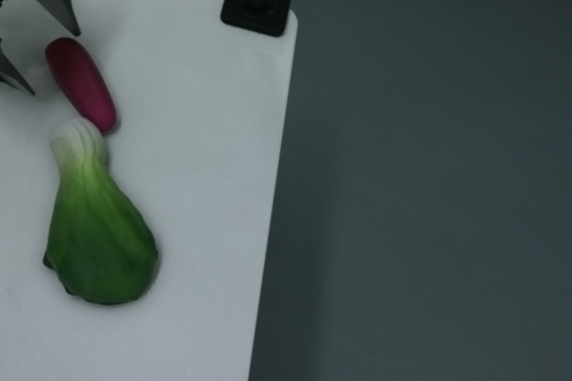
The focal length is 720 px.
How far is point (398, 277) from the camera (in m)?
1.518
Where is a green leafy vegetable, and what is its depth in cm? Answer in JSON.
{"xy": [90, 239], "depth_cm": 59.8}
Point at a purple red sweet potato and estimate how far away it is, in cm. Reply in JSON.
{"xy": [99, 109], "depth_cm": 69.0}
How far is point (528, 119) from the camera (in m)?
1.834
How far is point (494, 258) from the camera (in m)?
1.584
